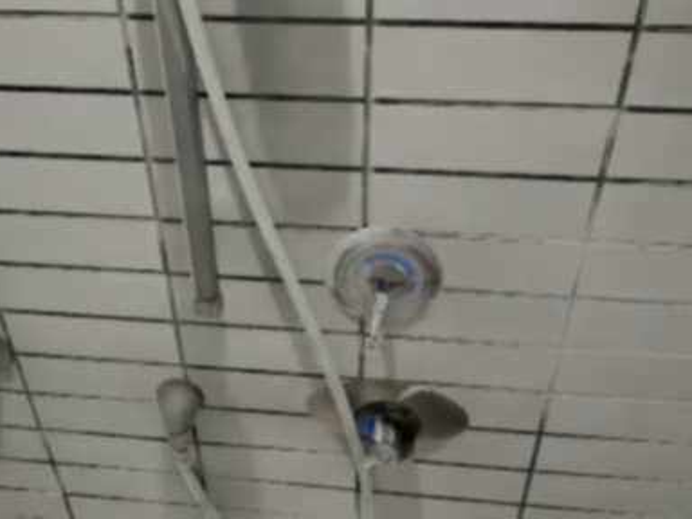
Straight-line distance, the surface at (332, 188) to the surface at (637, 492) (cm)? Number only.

60.2

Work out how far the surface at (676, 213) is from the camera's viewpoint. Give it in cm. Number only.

73.4

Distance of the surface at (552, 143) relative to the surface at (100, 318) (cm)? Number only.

57.3

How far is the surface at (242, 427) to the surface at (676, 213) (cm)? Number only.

59.5

